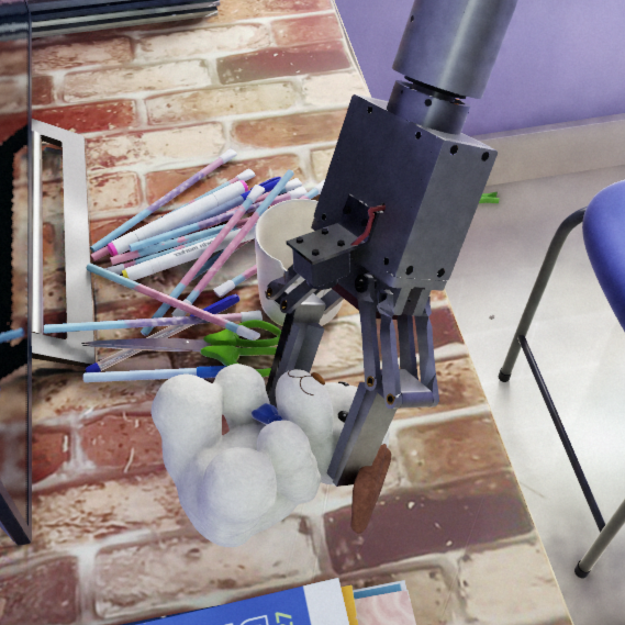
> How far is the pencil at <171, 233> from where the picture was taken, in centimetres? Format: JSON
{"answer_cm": 85.1}
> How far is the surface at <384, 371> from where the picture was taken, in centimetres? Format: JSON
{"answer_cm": 48.4}
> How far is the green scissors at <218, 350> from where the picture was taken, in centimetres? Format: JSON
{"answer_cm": 77.0}
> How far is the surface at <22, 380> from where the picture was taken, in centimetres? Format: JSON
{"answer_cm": 69.3}
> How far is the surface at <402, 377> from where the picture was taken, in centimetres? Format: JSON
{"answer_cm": 49.9}
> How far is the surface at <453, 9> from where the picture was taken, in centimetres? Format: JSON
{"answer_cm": 44.6}
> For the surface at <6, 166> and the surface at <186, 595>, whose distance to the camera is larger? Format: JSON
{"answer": "surface at <6, 166>"}
